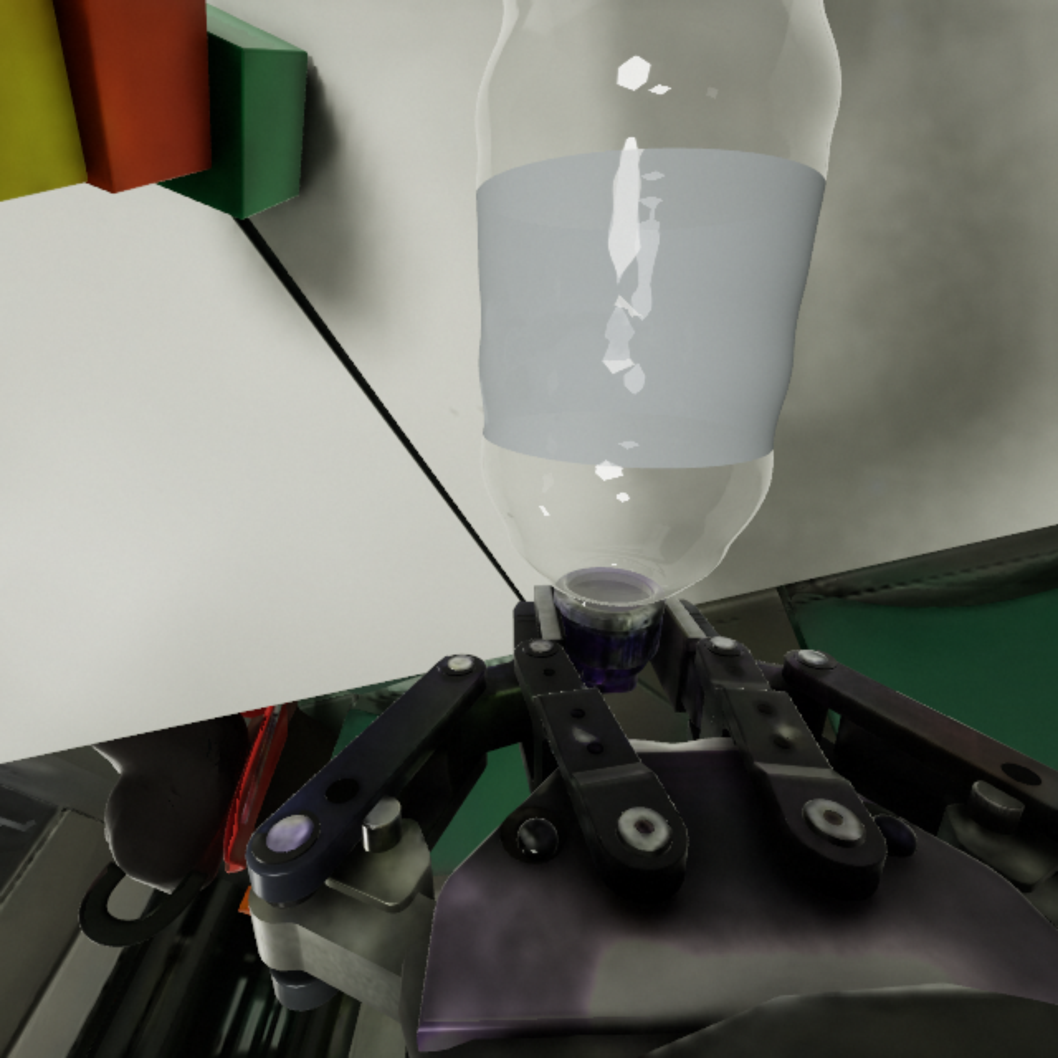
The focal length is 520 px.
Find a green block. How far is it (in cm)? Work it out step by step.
Pixel: (242, 81)
Edge pixels: (221, 211), (271, 34)
Apparent size = sqrt((271 - 221)^2 + (211 - 34)^2) = 184 px
Physical size ≈ 6.3 cm
Distance = focal length * physical size / apparent size = 520 * 6.3 / 184 = 17.8 cm
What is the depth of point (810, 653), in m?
0.117
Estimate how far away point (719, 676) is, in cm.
11.0
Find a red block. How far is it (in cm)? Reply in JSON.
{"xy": [133, 128], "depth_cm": 14.2}
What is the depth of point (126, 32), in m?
0.130
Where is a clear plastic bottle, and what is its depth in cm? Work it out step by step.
Pixel: (595, 377)
Edge pixels: (481, 306), (799, 306)
Apparent size = 799 - 481 = 318 px
Physical size ≈ 6.2 cm
Distance = focal length * physical size / apparent size = 520 * 6.2 / 318 = 10.1 cm
